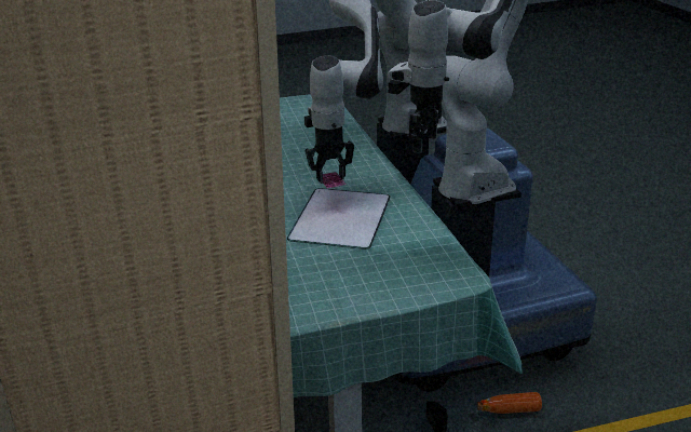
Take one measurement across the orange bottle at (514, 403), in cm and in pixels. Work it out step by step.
True size ≈ 20.8 cm
Endpoints: (477, 406), (541, 401)
Size in the image = √((541 - 477)² + (406 - 401)²) = 64 px
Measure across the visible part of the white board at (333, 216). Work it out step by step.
True size ≈ 23.0 cm
Endpoints: (300, 213), (381, 222)
Size in the image = √((381 - 300)² + (222 - 213)²) = 81 px
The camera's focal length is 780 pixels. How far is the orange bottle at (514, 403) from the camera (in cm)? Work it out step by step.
Depth = focal length · true size / size in the image = 780 · 20.8 / 64 = 253.5 cm
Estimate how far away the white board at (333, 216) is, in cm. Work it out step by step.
Depth = focal length · true size / size in the image = 780 · 23.0 / 81 = 221.5 cm
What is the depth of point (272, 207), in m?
1.251
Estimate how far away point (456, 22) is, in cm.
175.0
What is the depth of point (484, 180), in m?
2.216
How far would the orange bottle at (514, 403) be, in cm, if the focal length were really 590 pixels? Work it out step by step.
Depth = focal length · true size / size in the image = 590 · 20.8 / 64 = 191.8 cm
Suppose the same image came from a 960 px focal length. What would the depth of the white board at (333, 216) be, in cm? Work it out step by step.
Depth = focal length · true size / size in the image = 960 · 23.0 / 81 = 272.6 cm
